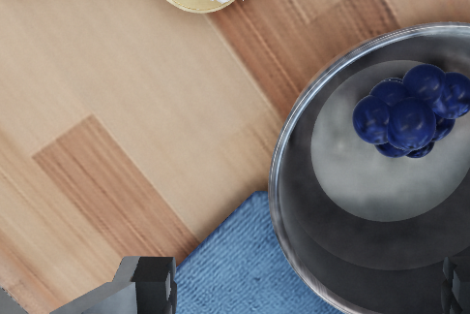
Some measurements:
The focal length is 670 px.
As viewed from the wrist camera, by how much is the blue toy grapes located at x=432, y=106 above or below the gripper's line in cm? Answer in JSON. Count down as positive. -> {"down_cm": -3.4}
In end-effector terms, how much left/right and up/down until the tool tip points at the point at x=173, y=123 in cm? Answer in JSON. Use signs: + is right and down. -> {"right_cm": -5.1, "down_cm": -2.3}
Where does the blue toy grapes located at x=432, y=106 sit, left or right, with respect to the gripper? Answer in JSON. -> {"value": "right"}
